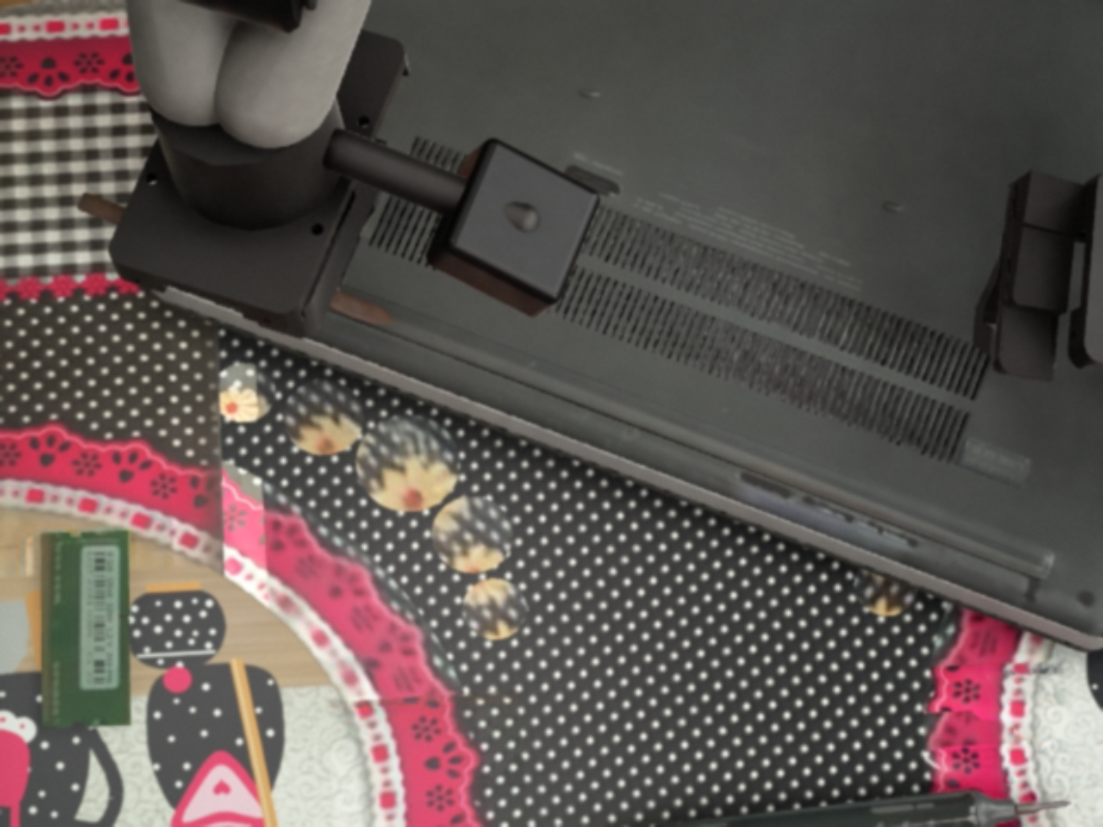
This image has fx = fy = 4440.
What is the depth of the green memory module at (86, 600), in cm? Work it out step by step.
Actual size ≈ 6.9 cm
Opposite edges: (86, 532), (86, 726)
Size in pixels = 726 − 532 = 194 px
Depth = focal length × actual size ÷ size in pixels = 4440 × 6.9 ÷ 194 = 157.9 cm
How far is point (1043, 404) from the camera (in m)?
1.532
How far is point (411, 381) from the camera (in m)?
1.534
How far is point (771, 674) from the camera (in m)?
1.520
